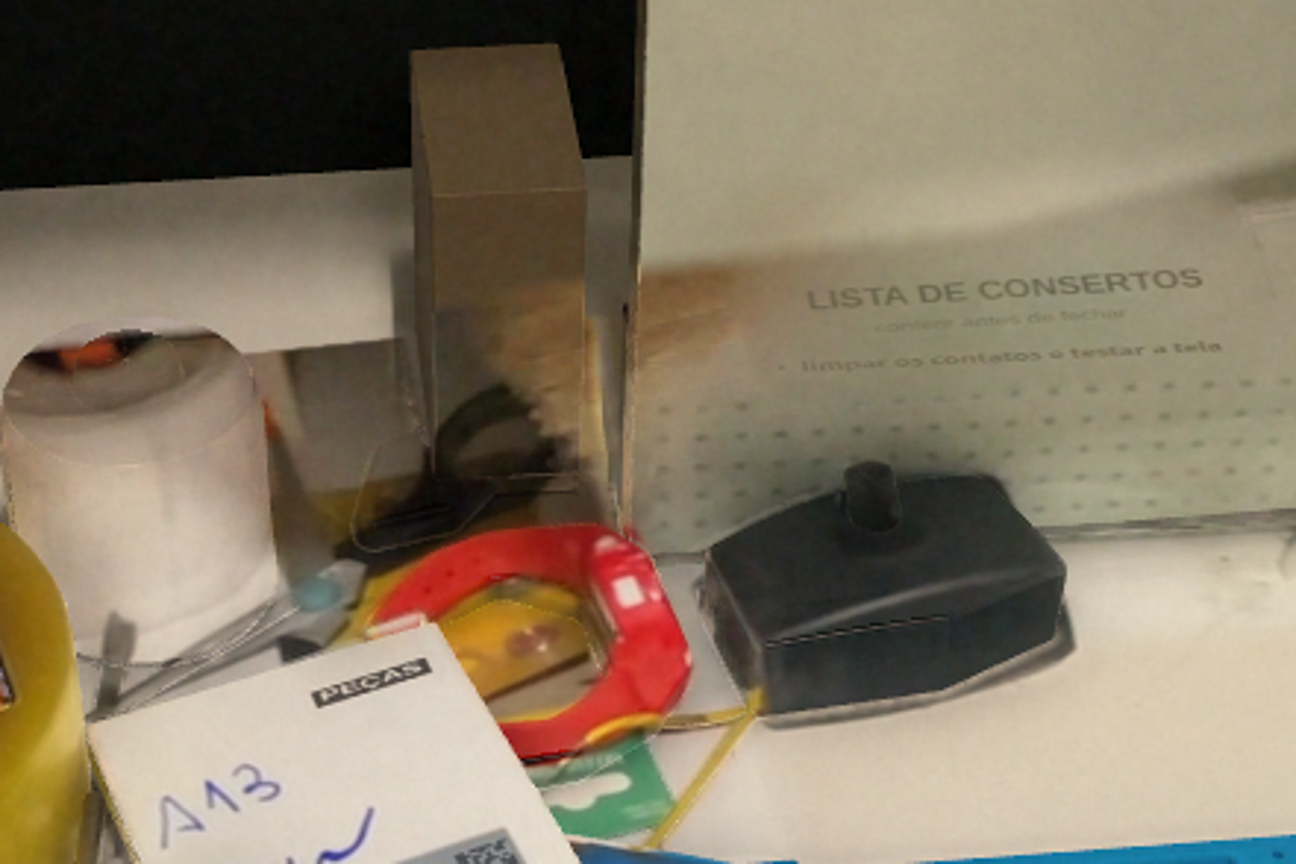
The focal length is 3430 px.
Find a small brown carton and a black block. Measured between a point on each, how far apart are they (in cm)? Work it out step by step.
Small brown carton: at (489, 415), depth ≈ 78.0 cm
Black block: at (930, 568), depth ≈ 74.9 cm
Difference in the image plane ≈ 10.3 cm
Depth difference = 78.0 - 74.9 = 3.1 cm
Total distance = sqrt(difference in the image plane^2 + depth difference^2) = sqrt(10.3^2 + 3.1^2) = 10.8 cm
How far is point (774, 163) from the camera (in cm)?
74.0
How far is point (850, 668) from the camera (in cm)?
74.2
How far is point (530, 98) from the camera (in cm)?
76.6
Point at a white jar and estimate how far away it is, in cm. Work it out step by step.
Pixel: (127, 471)
Edges: (121, 318), (152, 664)
Size in pixels = sqrt((152 - 121)^2 + (664 - 318)^2) = 347 px
Physical size ≈ 7.7 cm
Distance = focal length * physical size / size in pixels = 3430 * 7.7 / 347 = 76.1 cm
